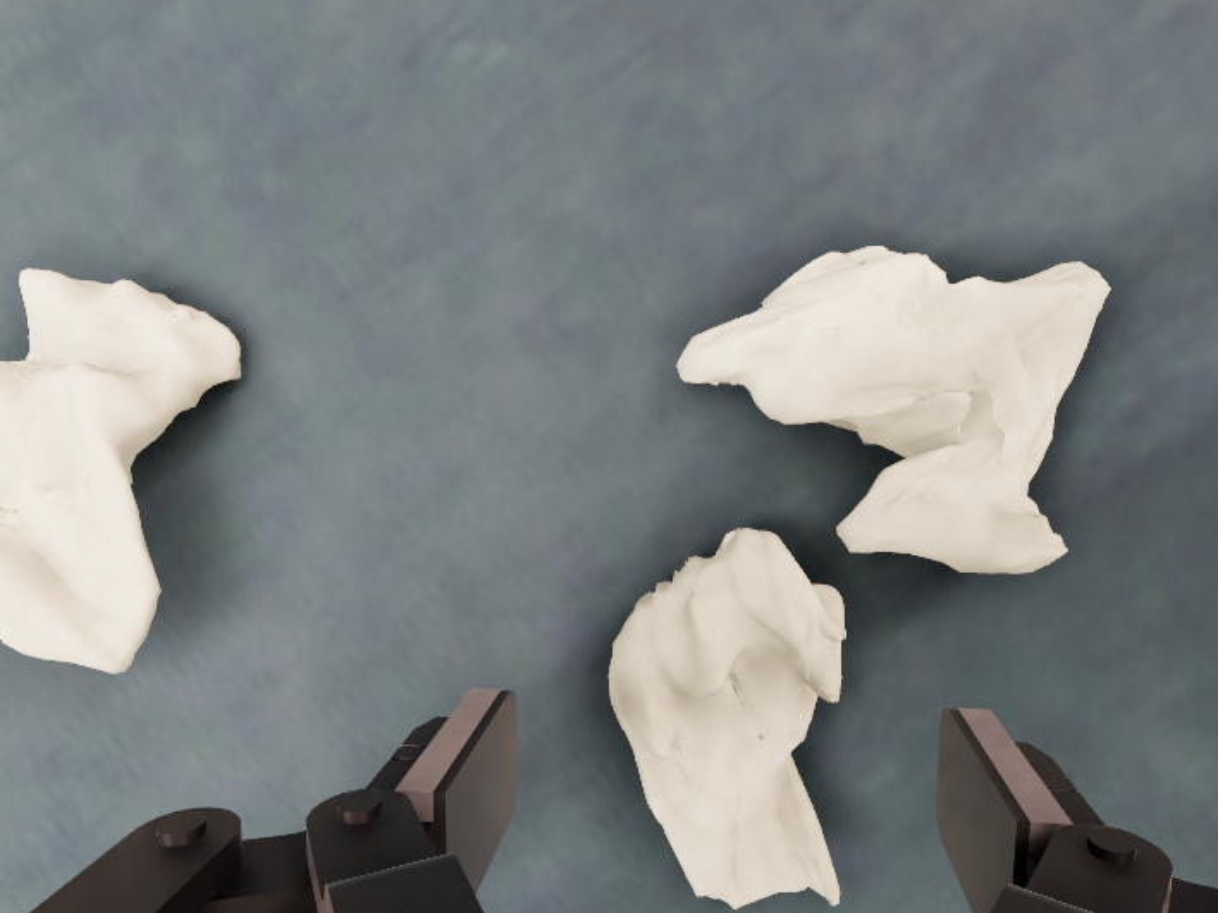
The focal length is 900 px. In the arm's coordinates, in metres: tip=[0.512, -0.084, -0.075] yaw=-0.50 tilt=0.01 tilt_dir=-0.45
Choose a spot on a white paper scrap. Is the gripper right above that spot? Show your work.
White paper scrap: pixel (737, 637)
Spot straight below the gripper: (723, 695)
Gap right in the image ≈ 0.002 m
Gap up in the image ≈ 0.013 m
Image right, in the arm's axes = (cos(yaw), sin(yaw)) = (cos(-0.50), sin(-0.50)) = (0.878, -0.479)
Image up, in the arm's axes = (-sin(yaw), cos(yaw)) = (0.479, 0.878)
Move = gap right × image right + gap up × image up = 0.002 × (0.878, -0.479) + 0.013 × (0.479, 0.878) = (0.008, 0.010) m
New position = tip + move = (0.512, -0.084) + (0.008, 0.010) = (0.520, -0.074) m
Distance to move = √(0.008² + 0.010²) = 0.013 m
Lined up (within 0.02 m)? 0.013 < 0.02, so yes
